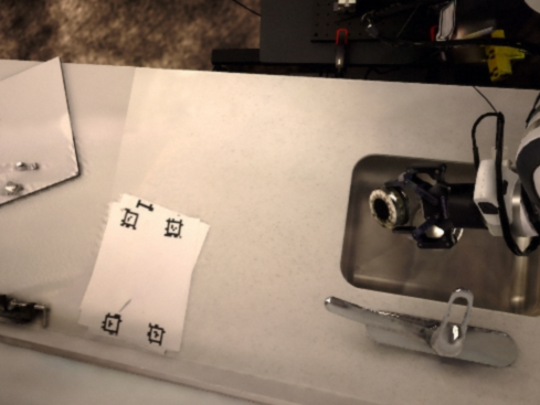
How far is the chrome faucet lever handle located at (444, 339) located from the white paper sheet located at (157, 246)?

About 573 mm

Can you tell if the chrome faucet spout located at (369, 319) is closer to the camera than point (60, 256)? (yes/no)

Yes

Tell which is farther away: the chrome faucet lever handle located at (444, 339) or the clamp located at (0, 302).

The clamp

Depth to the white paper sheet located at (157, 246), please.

About 901 mm

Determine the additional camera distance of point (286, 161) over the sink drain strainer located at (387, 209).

About 121 mm

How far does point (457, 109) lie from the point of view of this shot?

About 839 mm

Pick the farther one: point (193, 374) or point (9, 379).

Point (193, 374)

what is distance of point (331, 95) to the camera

About 886 mm

